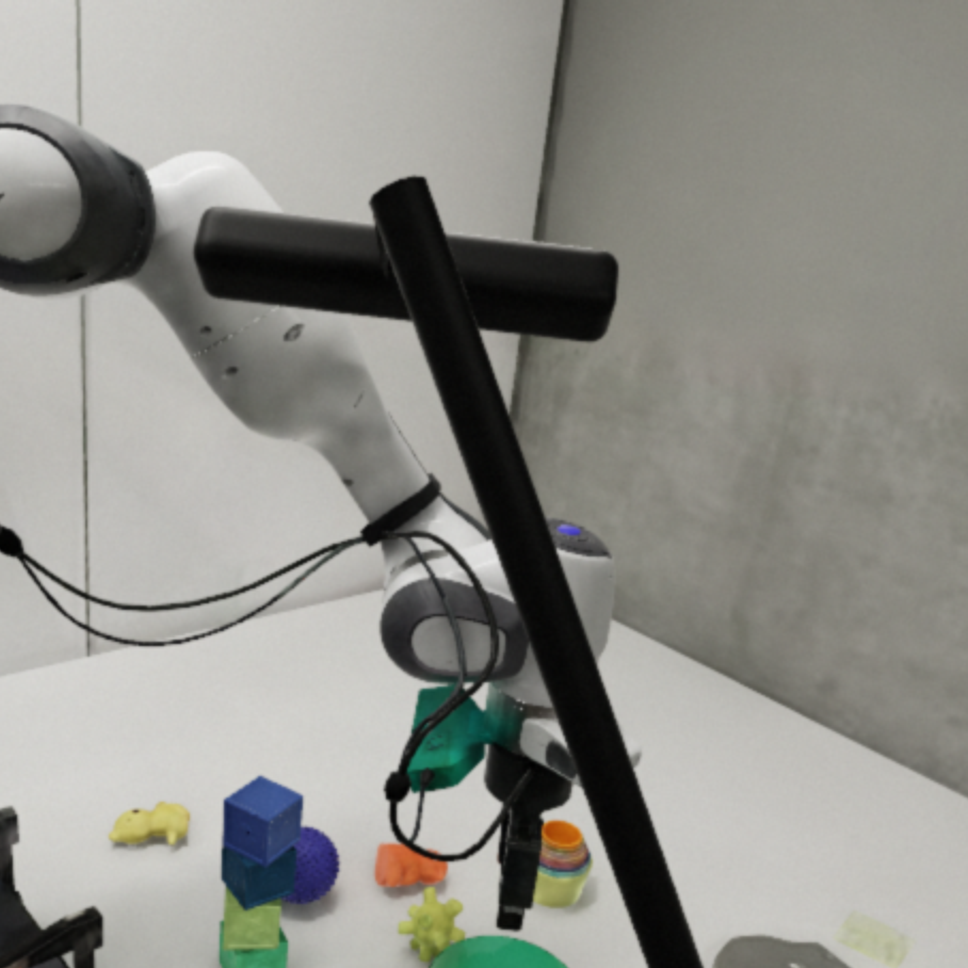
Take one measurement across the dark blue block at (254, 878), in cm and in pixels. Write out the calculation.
Physical size ≈ 7.3 cm
Opposite edges: (222, 878), (294, 878)
Size in the image = 294 - 222 = 72 px
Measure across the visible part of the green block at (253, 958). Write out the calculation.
Physical size ≈ 7.2 cm
Opposite edges: (219, 958), (287, 958)
Size in the image = 287 - 219 = 68 px
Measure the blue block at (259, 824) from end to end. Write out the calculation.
Physical size ≈ 7.5 cm
Opposite edges: (243, 857), (279, 785)
Size in the image = √((279 - 243)² + (857 - 785)²) = 80 px
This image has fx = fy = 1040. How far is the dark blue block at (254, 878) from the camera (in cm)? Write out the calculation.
Depth = focal length · physical size / size in the image = 1040 · 7.3 / 72 = 105.4 cm
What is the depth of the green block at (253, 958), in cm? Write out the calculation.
Depth = focal length · physical size / size in the image = 1040 · 7.2 / 68 = 110.1 cm
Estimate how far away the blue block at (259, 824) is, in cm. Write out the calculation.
Depth = focal length · physical size / size in the image = 1040 · 7.5 / 80 = 97.5 cm
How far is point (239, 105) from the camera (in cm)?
145.7
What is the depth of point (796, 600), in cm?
170.7
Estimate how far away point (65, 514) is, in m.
1.522
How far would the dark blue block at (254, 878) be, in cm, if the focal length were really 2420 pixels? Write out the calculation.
Depth = focal length · physical size / size in the image = 2420 · 7.3 / 72 = 245.4 cm
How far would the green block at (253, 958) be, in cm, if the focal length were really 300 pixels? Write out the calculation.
Depth = focal length · physical size / size in the image = 300 · 7.2 / 68 = 31.8 cm
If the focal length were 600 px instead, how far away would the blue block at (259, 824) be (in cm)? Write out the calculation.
Depth = focal length · physical size / size in the image = 600 · 7.5 / 80 = 56.2 cm
